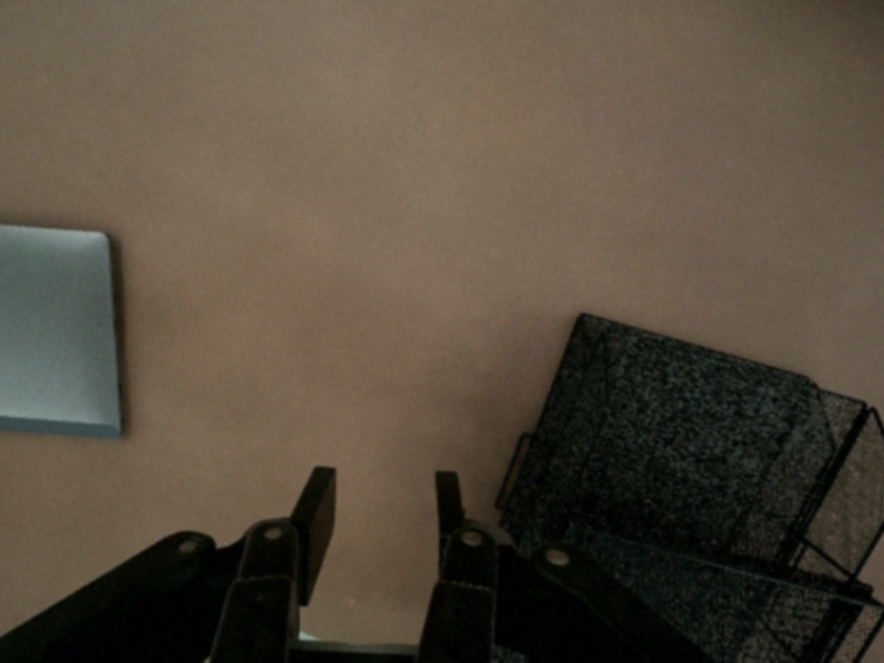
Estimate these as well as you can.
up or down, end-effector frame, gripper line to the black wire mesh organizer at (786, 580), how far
Down: 6.2 inches.
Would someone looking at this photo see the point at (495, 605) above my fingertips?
No.
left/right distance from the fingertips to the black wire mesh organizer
Right: 11.2 inches.
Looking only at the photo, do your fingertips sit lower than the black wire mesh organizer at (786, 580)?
No.
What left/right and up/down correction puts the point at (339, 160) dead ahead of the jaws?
Left: 2.4 inches; up: 6.6 inches.
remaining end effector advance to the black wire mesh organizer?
7.1 inches.
